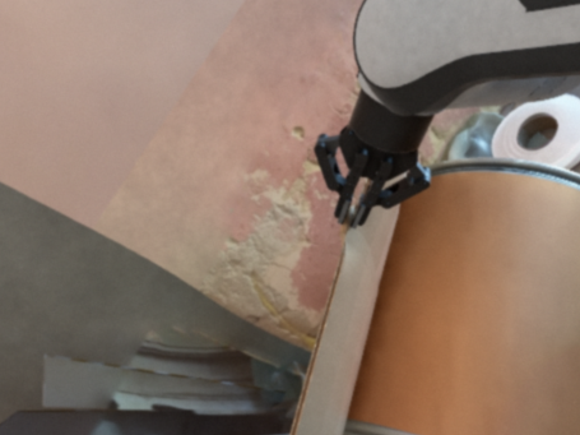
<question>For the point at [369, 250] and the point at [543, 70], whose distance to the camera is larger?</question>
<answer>The point at [369, 250]</answer>
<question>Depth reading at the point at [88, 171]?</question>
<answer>38.0 in</answer>
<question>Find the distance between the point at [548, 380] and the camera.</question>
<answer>25.8 in</answer>
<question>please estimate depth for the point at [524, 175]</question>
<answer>30.6 in</answer>
